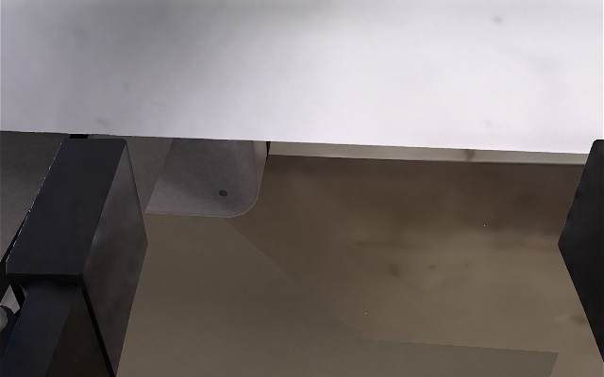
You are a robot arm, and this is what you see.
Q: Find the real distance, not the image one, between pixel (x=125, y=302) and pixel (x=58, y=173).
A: About 1.7cm apart.
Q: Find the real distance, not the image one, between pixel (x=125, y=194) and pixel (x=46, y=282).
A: About 1.8cm apart.
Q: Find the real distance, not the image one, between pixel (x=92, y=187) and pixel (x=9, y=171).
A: About 54.7cm apart.
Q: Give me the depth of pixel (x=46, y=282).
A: That's 6.6cm.
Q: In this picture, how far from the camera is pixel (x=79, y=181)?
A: Looks like 7.6cm.
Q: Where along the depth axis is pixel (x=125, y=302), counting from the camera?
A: Estimated at 8.2cm.
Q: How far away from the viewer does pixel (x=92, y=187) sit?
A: I'd say 7.5cm.
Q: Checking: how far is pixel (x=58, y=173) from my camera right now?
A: 7.7cm from the camera.
